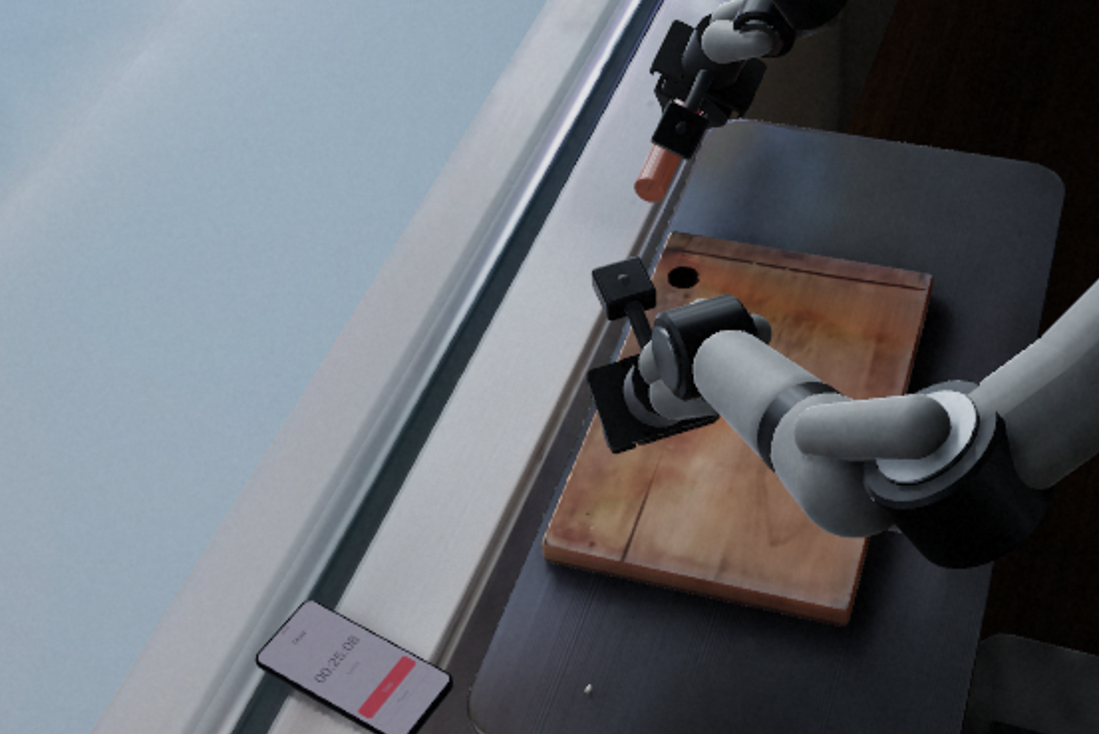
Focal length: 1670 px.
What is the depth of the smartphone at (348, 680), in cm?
141.8
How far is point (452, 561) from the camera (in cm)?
142.3
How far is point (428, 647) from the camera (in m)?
1.363
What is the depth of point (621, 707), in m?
1.317
